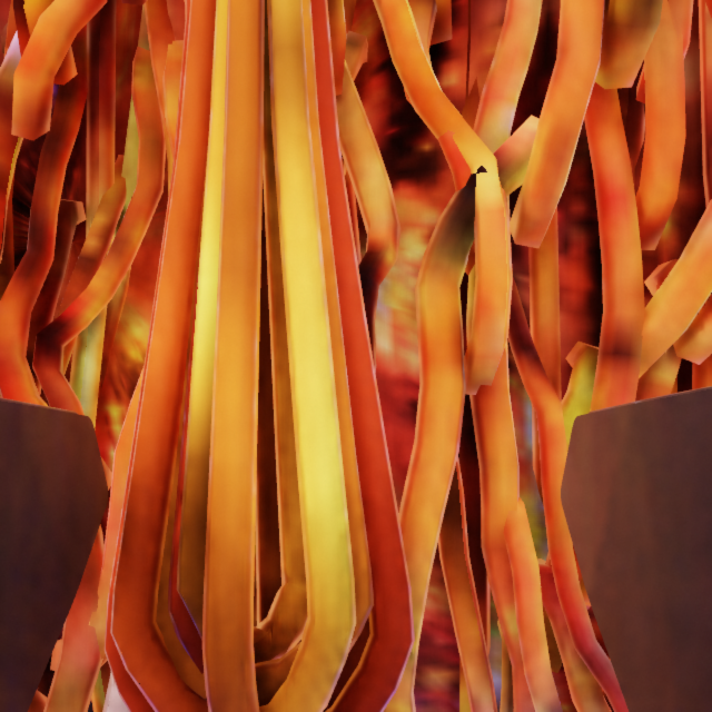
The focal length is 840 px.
range to the orange strands at 476,229 = 0.117 m
pixel 611,379/pixel 377,619 farther from lens = pixel 611,379
pixel 100,279 distance from lens = 0.141 m
